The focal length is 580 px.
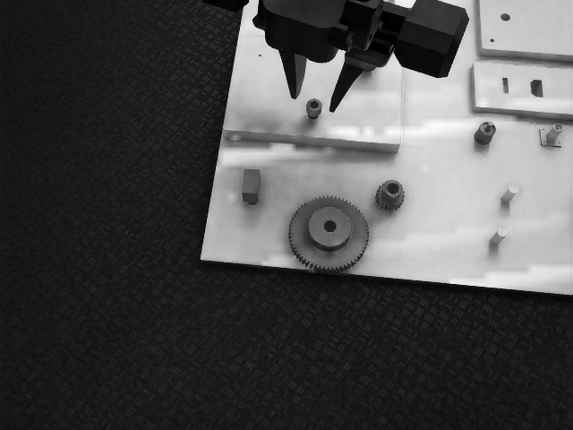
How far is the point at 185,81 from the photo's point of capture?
1.736ft

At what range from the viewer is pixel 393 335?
432 millimetres

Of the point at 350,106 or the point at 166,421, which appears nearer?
the point at 166,421

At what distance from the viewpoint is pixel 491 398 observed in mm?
413

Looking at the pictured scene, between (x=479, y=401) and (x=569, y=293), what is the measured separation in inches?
4.36

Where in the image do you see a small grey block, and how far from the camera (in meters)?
[253,185], 0.448 meters

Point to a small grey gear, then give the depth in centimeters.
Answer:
(385, 199), 45.7 centimeters

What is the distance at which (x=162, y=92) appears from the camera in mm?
524

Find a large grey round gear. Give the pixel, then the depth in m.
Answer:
[317,225], 0.440 m

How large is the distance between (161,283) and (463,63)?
1.096ft

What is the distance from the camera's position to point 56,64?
0.538 meters

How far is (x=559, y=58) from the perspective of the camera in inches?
20.79

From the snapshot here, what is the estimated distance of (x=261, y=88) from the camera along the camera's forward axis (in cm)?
50.1

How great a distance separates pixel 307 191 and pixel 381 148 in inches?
2.90

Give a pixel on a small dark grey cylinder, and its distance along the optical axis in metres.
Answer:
[486, 128], 0.482 metres

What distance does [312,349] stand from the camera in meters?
0.428

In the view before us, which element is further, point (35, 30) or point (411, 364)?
point (35, 30)

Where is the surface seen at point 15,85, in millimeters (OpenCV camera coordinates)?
(-249, -119, 528)

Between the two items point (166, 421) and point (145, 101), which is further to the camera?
point (145, 101)

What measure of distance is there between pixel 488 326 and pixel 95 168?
1.129 feet

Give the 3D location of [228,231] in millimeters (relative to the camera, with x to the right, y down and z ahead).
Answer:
(-46, 13, 460)
